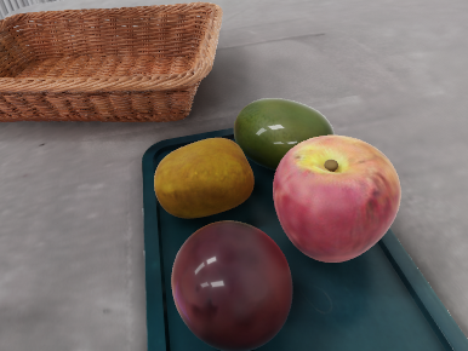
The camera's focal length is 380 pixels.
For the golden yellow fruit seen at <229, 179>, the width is 6.8 cm.
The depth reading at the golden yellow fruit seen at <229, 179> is 24.6 cm.
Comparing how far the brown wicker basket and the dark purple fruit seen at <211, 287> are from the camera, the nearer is the dark purple fruit.
